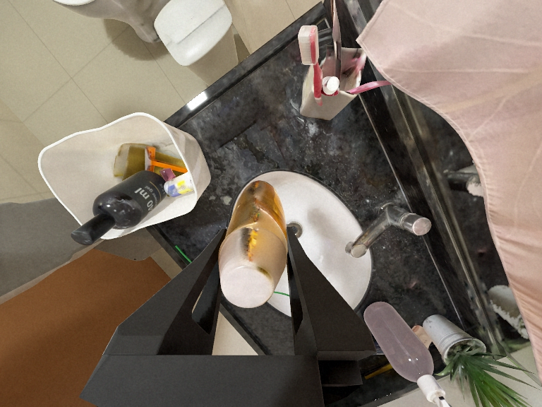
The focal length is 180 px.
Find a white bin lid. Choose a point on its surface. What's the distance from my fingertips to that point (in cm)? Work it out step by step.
Where the fingertips would meet: pixel (256, 234), depth: about 13.2 cm
White bin lid: pixel (183, 38), depth: about 73.3 cm
Forward = object depth - fingertip depth = 73.3 - 13.2 = 60.1 cm
Right of the fingertips: about -35.2 cm
Down from the fingertips: about -70.8 cm
Straight-line distance = sqrt(forward^2 + right^2 + down^2) = sqrt(60.1^2 + (-35.2)^2 + (-70.8)^2) = 99.3 cm
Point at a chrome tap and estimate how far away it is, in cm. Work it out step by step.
Pixel: (389, 209)
Edge pixels: (356, 257), (401, 208)
Size in pixels = sqrt((401 - 356)^2 + (257 - 208)^2) = 67 px
Actual size: about 12.2 cm
Depth = focal length * actual size / size in pixels = 180 * 12.2 / 67 = 32.8 cm
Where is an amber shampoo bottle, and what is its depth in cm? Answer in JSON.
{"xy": [265, 208], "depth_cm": 12.3}
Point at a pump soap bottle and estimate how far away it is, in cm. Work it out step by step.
Pixel: (392, 329)
Edge pixels: (383, 352), (412, 330)
Size in pixels = sqrt((412 - 383)^2 + (352 - 330)^2) = 36 px
Actual size: about 7.1 cm
Depth = focal length * actual size / size in pixels = 180 * 7.1 / 36 = 35.5 cm
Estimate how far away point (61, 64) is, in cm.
104.6
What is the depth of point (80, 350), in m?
0.809
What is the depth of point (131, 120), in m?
0.205
